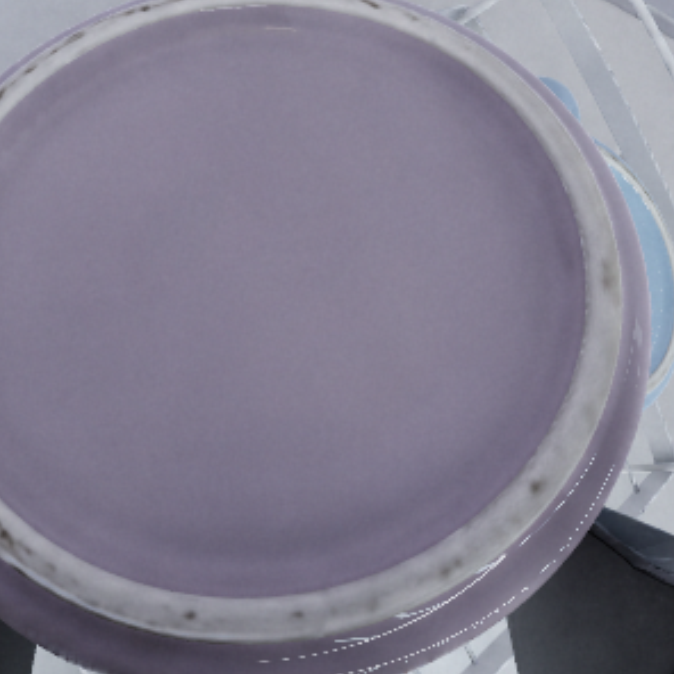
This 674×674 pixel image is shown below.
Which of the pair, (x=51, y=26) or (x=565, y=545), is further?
(x=51, y=26)

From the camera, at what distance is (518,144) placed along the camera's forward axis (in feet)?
0.321

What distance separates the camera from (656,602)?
3.00 inches

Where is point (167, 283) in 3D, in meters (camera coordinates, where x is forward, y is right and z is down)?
(0.090, -0.020, -0.007)

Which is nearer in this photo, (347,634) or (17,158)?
(347,634)

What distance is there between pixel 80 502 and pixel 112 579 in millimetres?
10

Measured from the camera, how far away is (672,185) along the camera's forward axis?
20.07 inches

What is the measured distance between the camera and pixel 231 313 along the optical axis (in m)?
0.089

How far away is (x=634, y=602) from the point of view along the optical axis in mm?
82

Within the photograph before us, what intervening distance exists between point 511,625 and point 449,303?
0.241ft

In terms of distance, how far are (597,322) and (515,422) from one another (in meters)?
0.016

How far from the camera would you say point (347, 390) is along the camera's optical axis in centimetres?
8.5

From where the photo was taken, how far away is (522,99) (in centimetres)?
9.8

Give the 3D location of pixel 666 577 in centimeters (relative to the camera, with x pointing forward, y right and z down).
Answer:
(7.6, 3.7, 2.6)

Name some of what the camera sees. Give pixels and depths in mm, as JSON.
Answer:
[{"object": "purple cup", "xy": [278, 199], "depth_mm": 95}]

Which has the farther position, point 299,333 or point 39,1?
point 39,1

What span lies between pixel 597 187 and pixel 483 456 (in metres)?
0.039

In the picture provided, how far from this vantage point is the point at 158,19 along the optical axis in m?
0.102
